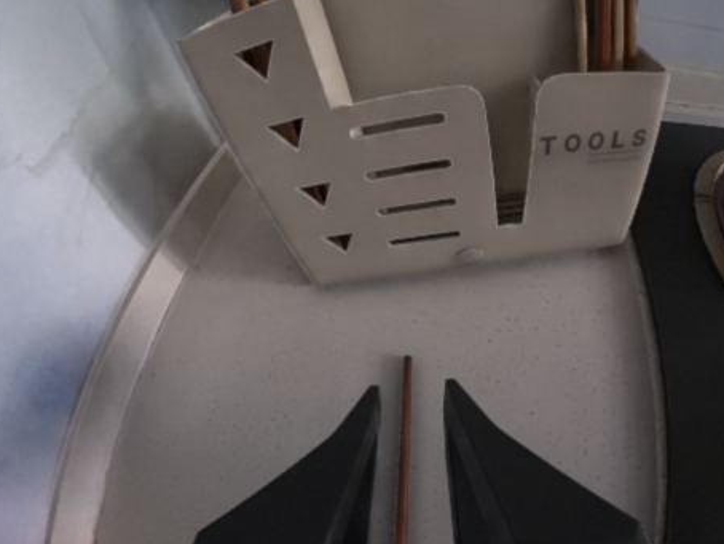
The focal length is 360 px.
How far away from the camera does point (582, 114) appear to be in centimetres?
12.5

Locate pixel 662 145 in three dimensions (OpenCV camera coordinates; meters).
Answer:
(0.255, -0.103, 0.212)

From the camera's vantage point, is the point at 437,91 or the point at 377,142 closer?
the point at 437,91

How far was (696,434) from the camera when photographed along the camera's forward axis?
0.11 m

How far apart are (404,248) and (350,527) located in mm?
155

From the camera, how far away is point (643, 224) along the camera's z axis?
0.18 m

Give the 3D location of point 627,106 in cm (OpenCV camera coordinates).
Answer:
(11.9, -7.4, 11.7)

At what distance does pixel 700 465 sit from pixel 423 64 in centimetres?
25.4

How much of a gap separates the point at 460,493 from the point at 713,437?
157 mm

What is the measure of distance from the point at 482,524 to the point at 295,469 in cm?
5.3

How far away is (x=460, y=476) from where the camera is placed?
0.277 ft

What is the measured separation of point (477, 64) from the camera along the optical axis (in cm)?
15.2

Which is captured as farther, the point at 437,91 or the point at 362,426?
the point at 437,91

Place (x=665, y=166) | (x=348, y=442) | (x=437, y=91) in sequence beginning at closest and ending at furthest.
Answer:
1. (x=348, y=442)
2. (x=437, y=91)
3. (x=665, y=166)

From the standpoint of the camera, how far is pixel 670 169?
19.8cm

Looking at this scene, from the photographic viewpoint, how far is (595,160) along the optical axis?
14.4cm

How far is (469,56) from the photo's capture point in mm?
149
